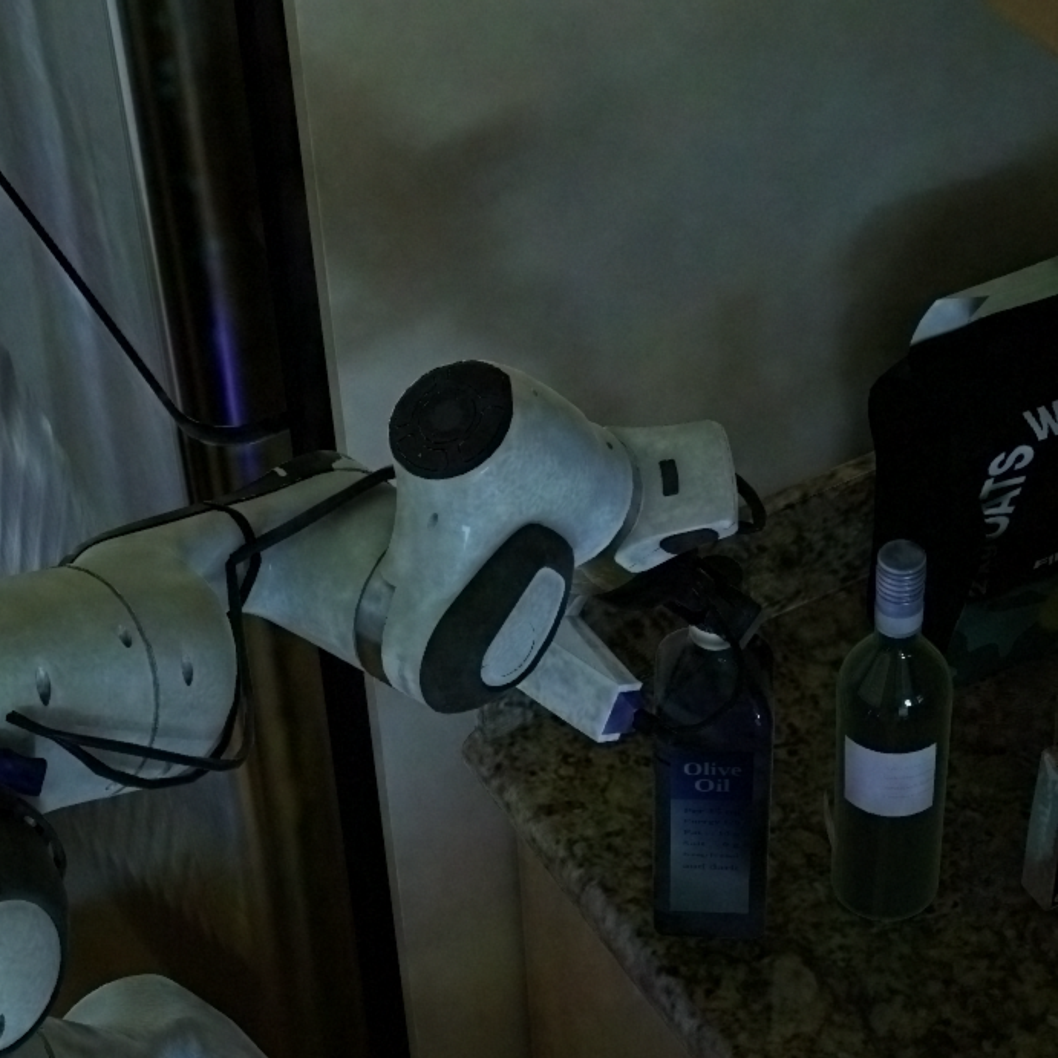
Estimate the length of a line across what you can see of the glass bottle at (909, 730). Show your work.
True size ~ 7.3 cm
Edges: (836, 725), (950, 734)
Apparent size = sqrt((950 - 836)**2 + (734 - 725)**2) = 114 px
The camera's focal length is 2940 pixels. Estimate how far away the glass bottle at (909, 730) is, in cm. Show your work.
Distance from the camera = focal length * true size / apparent size = 2940 * 7.3 / 114 = 188.3 cm
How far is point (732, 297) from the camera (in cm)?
201.8
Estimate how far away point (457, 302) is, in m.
1.90
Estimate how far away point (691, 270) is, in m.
1.98
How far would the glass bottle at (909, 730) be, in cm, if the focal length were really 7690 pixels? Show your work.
Distance from the camera = focal length * true size / apparent size = 7690 * 7.3 / 114 = 492.4 cm
